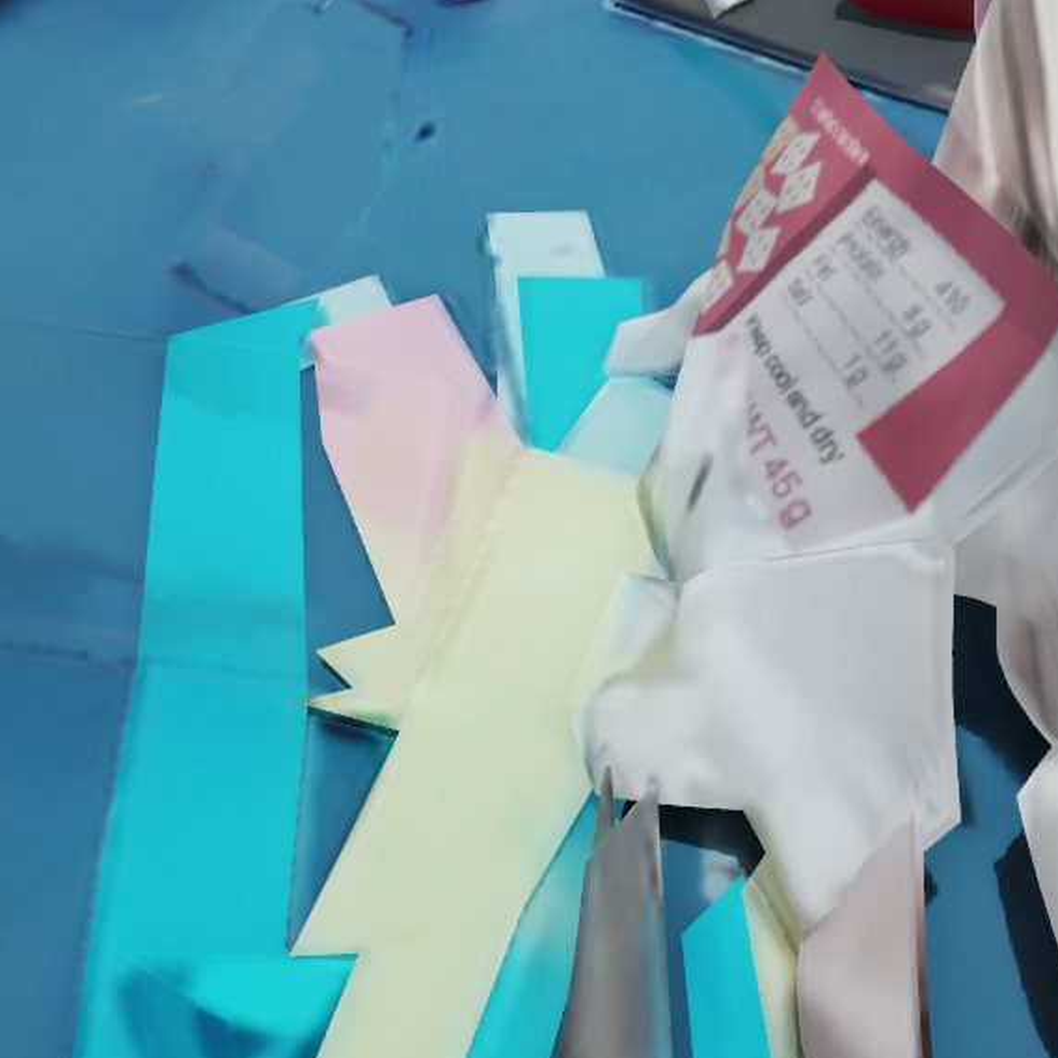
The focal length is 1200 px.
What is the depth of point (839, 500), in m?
0.238
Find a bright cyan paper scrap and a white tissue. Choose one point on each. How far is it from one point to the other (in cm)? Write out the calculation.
Bright cyan paper scrap: pixel (226, 1029), depth ≈ 20.3 cm
White tissue: pixel (770, 714), depth ≈ 23.4 cm
Difference across the image ≈ 10.7 cm
Depth difference = 23.4 - 20.3 = 3.1 cm
Total distance = √(difference across the image² + depth difference²) = √(10.7² + 3.1²) = 11.1 cm
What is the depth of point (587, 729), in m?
0.246
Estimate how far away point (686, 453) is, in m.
0.271
